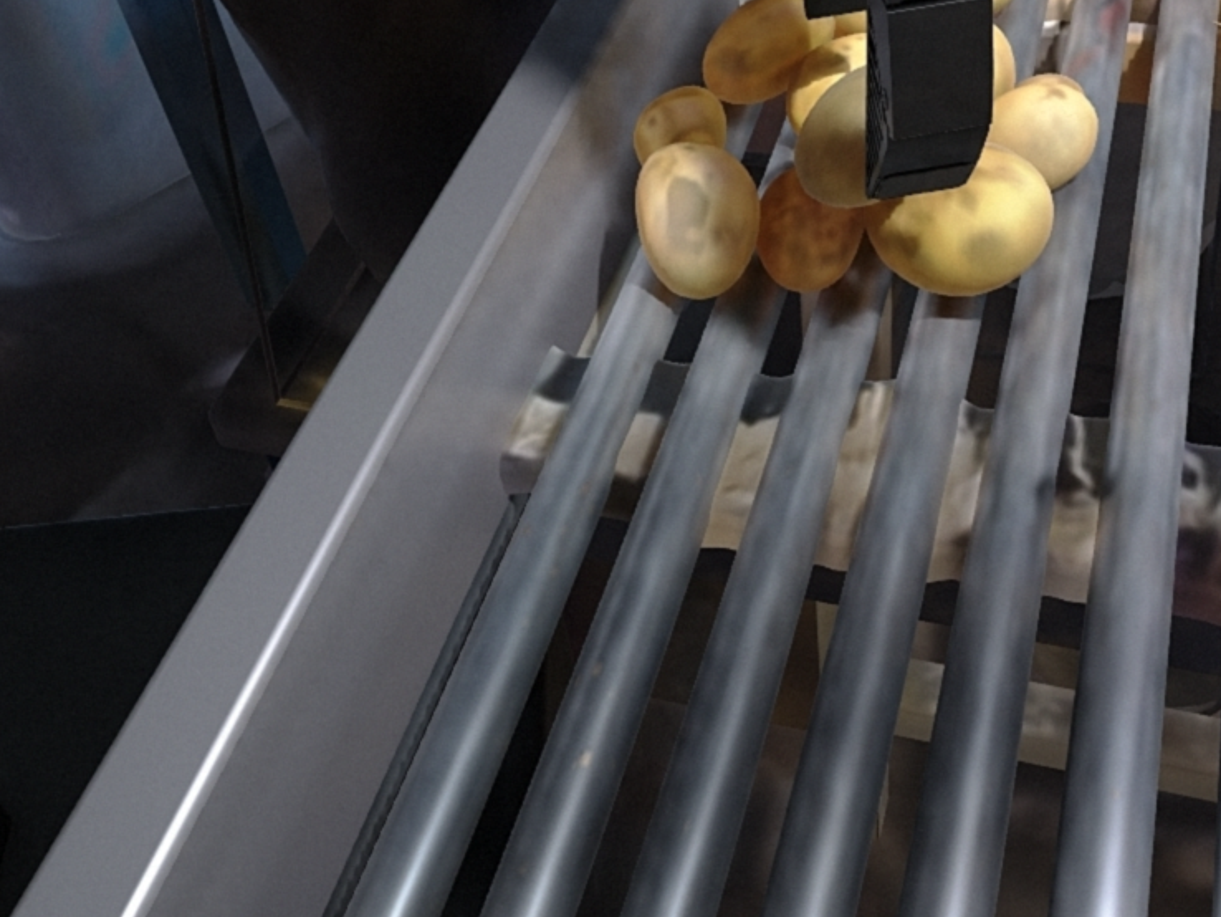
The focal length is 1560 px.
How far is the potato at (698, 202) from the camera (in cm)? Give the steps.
True size ~ 4.9 cm
Edges: (698, 142), (698, 299)
Size in pixels = 299 - 142 = 157 px
Depth = focal length * true size / size in pixels = 1560 * 4.9 / 157 = 48.7 cm
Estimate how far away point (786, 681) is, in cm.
117.3
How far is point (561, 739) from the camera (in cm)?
38.6
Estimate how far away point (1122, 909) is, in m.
0.339
